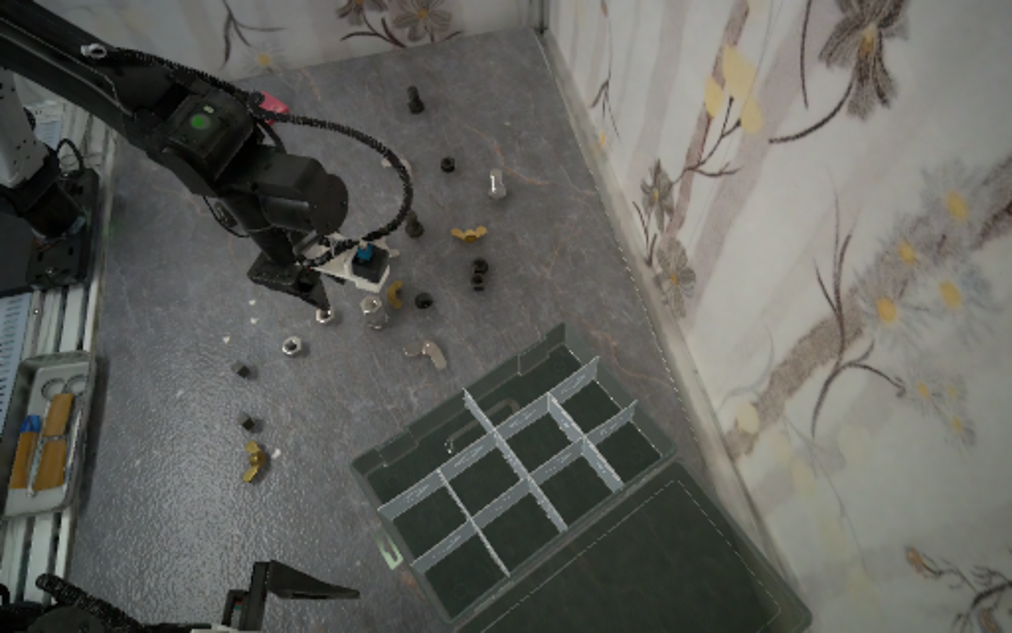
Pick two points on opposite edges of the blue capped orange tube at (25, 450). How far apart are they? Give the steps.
Physical size ~ 8.4 cm
Edge pixels: (16, 488), (34, 415)
Size in the image = sqrt((34 - 16)**2 + (488 - 415)**2) = 75 px
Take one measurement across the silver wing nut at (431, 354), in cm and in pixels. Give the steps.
Physical size ~ 5.0 cm
Edge pixels: (409, 344), (446, 361)
Size in the image = sqrt((446 - 409)**2 + (361 - 344)**2) = 41 px
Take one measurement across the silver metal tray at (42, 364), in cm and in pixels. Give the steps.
Physical size ~ 20.6 cm
Edge pixels: (29, 516), (57, 352)
Size in the image = sqrt((57 - 29)**2 + (516 - 352)**2) = 166 px
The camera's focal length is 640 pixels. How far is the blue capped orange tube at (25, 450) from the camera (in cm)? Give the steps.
Distance = focal length * physical size / size in the image = 640 * 8.4 / 75 = 71.7 cm
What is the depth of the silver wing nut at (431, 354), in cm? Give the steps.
Distance = focal length * physical size / size in the image = 640 * 5.0 / 41 = 78.0 cm
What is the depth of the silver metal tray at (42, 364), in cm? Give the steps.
Distance = focal length * physical size / size in the image = 640 * 20.6 / 166 = 79.4 cm
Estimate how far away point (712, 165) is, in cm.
66.2
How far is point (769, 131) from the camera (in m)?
0.55
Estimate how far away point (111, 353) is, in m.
0.82
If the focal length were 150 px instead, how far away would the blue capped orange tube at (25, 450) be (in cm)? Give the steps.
Distance = focal length * physical size / size in the image = 150 * 8.4 / 75 = 16.8 cm
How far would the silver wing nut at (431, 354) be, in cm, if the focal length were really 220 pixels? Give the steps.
Distance = focal length * physical size / size in the image = 220 * 5.0 / 41 = 26.8 cm
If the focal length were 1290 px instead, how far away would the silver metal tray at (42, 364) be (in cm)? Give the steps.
Distance = focal length * physical size / size in the image = 1290 * 20.6 / 166 = 160.1 cm
